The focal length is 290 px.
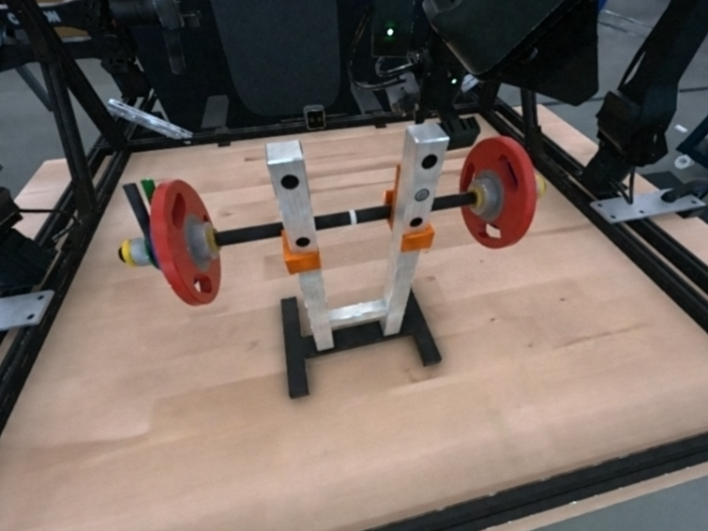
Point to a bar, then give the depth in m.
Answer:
[480,200], 0.248 m

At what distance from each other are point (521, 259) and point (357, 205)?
28.7 centimetres

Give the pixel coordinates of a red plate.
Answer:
[514,207]

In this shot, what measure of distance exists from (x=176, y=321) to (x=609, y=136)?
2.282ft

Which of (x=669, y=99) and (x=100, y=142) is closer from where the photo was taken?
(x=669, y=99)

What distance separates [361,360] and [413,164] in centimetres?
25.8

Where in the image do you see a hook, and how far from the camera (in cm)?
[414,238], 22.0 cm

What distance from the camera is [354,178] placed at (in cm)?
58.8

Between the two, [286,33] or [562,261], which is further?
[286,33]

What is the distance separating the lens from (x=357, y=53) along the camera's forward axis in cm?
153.5

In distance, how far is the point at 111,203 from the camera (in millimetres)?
547

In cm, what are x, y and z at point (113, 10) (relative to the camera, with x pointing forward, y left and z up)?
(62.5, 52.1, 55.2)

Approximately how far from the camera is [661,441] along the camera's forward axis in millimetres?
305

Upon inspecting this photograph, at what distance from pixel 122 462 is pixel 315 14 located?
56.48 inches

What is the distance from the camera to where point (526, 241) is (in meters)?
0.479

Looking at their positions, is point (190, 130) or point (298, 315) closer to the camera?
point (298, 315)

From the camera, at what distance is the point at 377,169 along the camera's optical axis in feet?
1.994

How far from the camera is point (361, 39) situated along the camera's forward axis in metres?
1.491

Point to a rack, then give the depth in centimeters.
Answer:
(398, 298), 29.9 centimeters

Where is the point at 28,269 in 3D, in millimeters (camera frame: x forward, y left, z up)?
(384, 432, -6)

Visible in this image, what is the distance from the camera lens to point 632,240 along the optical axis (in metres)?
0.458
